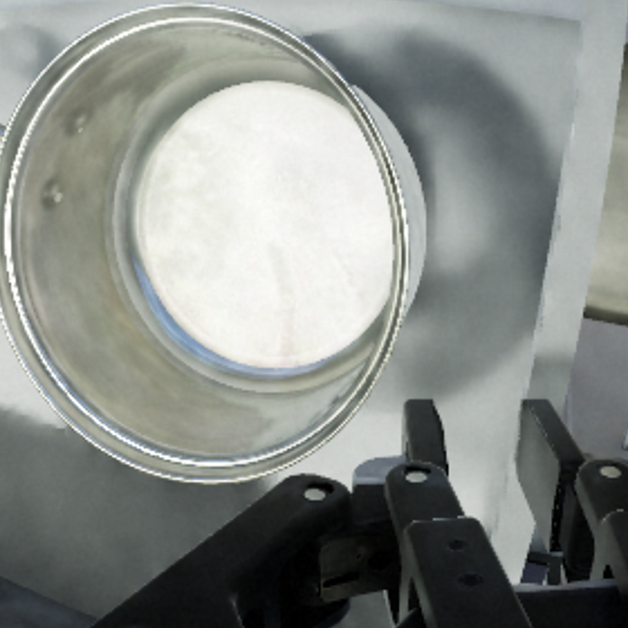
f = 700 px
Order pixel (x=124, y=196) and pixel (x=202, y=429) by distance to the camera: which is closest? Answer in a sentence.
Pixel (x=202, y=429) is closest.
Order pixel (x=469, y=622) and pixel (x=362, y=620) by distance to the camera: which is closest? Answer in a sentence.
Pixel (x=469, y=622) is closest.
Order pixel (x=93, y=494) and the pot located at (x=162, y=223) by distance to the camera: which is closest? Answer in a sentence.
The pot located at (x=162, y=223) is closest.
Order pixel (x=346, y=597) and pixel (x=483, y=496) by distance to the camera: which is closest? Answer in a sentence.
Pixel (x=346, y=597) is closest.
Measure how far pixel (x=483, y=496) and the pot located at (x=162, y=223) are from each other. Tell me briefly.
Around 20.8cm.
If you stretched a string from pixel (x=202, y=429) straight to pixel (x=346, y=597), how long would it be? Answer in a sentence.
They're about 17.9cm apart.
